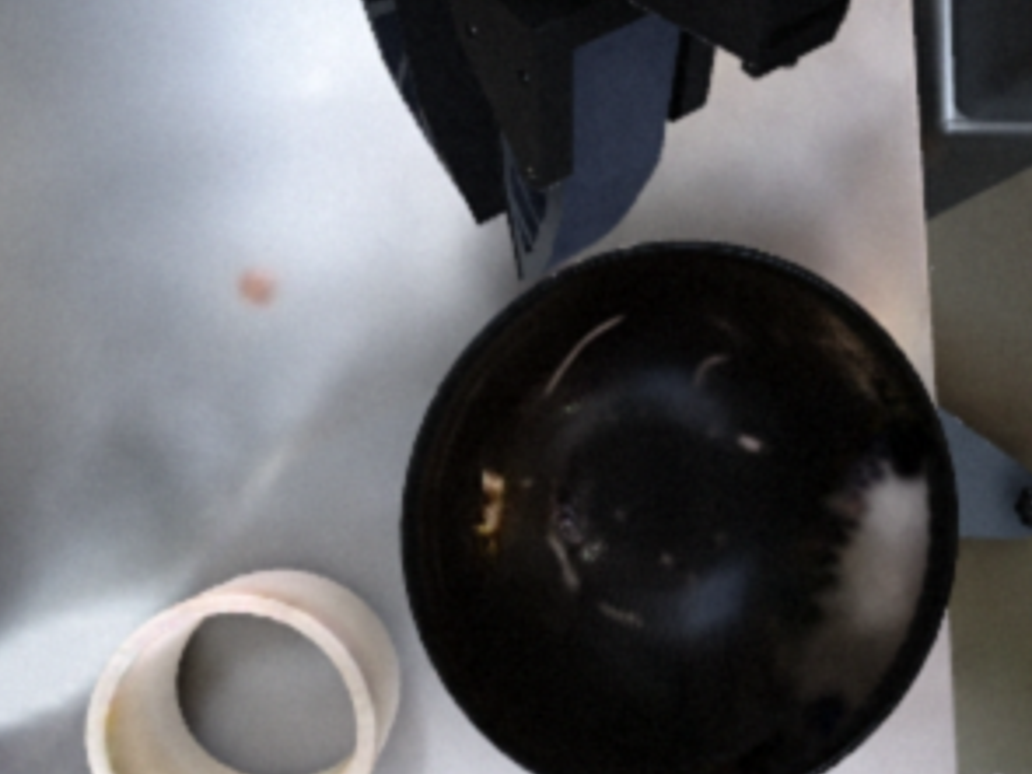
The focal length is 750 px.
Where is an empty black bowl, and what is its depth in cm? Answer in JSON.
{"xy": [778, 516], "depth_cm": 28.9}
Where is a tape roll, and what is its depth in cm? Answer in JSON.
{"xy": [148, 740], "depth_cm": 26.2}
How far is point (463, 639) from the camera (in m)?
0.24
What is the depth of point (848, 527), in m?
0.27
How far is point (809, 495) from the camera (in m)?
0.28
